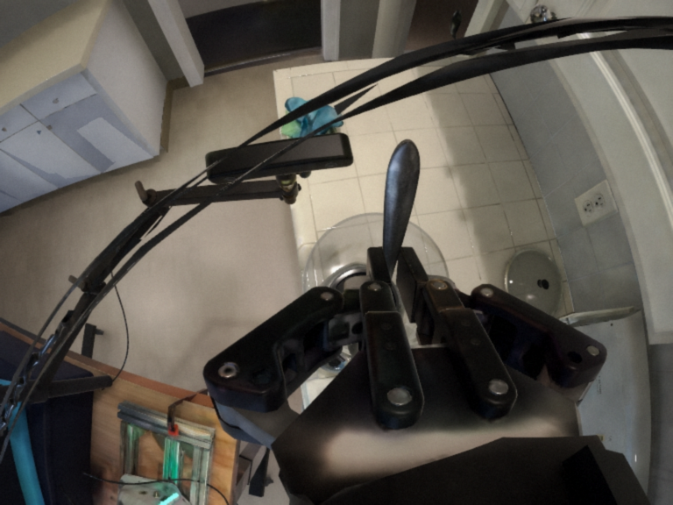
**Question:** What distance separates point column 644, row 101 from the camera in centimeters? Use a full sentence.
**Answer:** Point column 644, row 101 has a depth from the camera of 17.4 cm.

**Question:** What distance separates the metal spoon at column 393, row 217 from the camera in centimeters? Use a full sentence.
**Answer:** The metal spoon at column 393, row 217 has a depth from the camera of 14.5 cm.

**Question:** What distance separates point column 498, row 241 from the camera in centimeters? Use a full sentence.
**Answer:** Point column 498, row 241 has a depth from the camera of 70.5 cm.

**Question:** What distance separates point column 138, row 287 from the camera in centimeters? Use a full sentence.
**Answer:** Point column 138, row 287 has a depth from the camera of 156.6 cm.

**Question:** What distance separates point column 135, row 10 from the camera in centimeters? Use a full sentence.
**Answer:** Point column 135, row 10 has a depth from the camera of 119.8 cm.

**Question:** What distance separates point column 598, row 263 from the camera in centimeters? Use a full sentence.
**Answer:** Point column 598, row 263 has a depth from the camera of 56.8 cm.

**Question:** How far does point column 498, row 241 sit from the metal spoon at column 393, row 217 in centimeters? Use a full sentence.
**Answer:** The Euclidean distance from the metal spoon at column 393, row 217 to point column 498, row 241 measures 65.7 cm.

